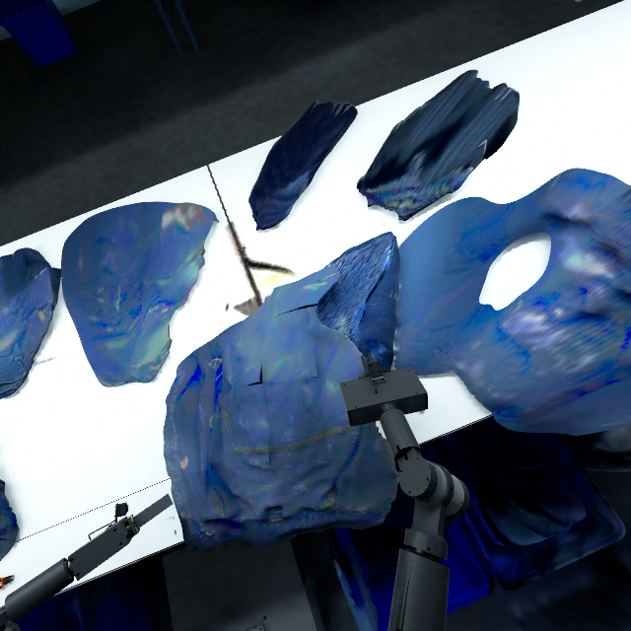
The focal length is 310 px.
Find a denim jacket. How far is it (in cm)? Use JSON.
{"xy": [277, 494], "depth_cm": 69.3}
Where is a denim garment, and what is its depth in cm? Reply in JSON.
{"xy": [120, 294], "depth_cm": 109.6}
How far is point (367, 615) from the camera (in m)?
1.07
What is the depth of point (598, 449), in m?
1.15
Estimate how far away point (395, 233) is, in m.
1.09
